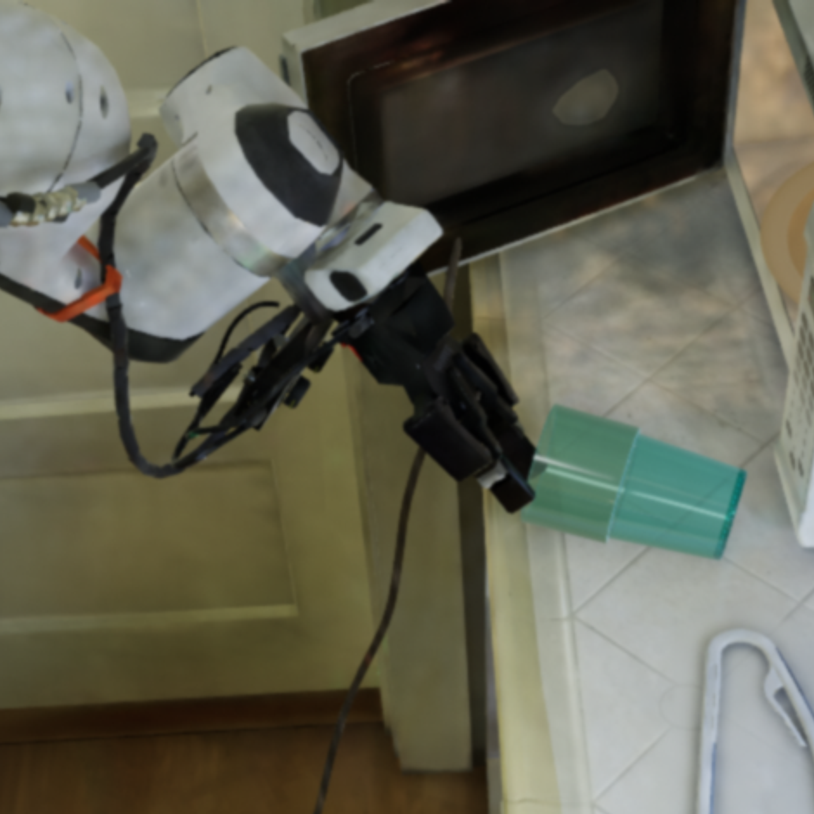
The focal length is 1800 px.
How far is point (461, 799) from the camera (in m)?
2.221
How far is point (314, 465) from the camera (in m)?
2.032
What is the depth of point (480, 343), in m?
1.261
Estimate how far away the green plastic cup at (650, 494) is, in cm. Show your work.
Real span ≈ 13.9 cm
Endpoints: (533, 461), (734, 518)
Span in the image = sqrt((734 - 533)^2 + (518 - 461)^2) = 209 px
Distance from the camera = focal length * real span / span in the image = 1800 * 13.9 / 209 = 119.7 cm
